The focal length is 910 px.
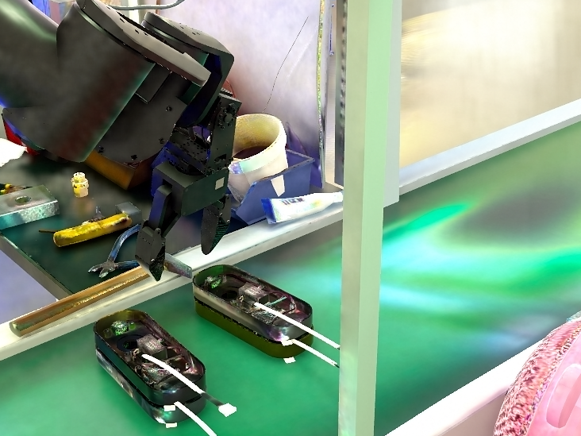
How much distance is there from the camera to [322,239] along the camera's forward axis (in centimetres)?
140.6

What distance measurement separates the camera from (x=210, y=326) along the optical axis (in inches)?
46.86

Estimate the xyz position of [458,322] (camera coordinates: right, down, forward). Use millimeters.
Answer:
(220, 137, 1193)

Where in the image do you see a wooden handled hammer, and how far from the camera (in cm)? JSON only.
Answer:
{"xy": [36, 323], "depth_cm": 114.7}

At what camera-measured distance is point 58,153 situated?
2.300ft

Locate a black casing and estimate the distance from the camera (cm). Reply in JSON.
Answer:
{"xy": [163, 376], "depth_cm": 103.1}

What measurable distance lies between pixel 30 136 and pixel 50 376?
486mm

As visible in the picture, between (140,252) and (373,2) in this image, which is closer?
(373,2)

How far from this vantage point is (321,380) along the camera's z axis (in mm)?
1085

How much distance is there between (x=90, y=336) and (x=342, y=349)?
0.471m

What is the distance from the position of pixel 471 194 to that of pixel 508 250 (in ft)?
0.662

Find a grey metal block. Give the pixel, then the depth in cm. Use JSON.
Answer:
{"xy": [40, 202], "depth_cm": 147.8}

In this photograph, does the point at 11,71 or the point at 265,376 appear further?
the point at 265,376

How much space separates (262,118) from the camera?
1491 millimetres

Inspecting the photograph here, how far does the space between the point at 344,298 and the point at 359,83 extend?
197 mm

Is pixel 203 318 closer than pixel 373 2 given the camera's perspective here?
No

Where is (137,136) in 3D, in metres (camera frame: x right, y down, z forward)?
(-0.133, -0.071, 0.790)

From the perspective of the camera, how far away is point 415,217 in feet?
4.826

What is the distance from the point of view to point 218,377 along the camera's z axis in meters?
1.091

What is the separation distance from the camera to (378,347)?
3.754 ft
